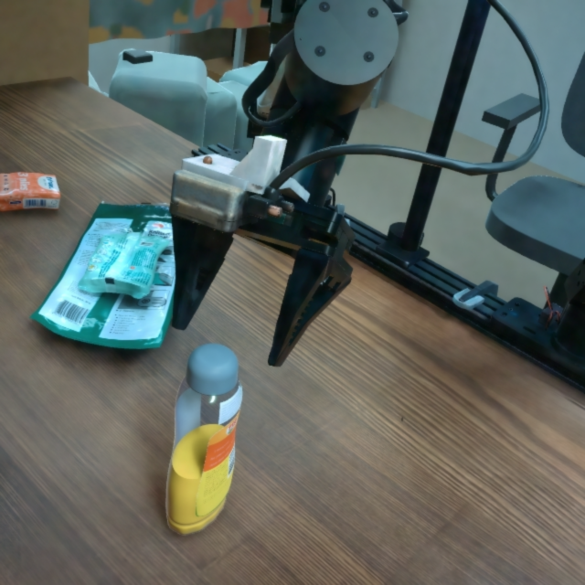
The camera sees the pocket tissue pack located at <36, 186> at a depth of 89.0 cm.
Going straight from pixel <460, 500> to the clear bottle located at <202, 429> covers 26.5 cm.
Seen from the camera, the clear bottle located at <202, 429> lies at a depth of 46.6 cm.
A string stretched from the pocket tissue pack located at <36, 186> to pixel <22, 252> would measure 12.0 cm.
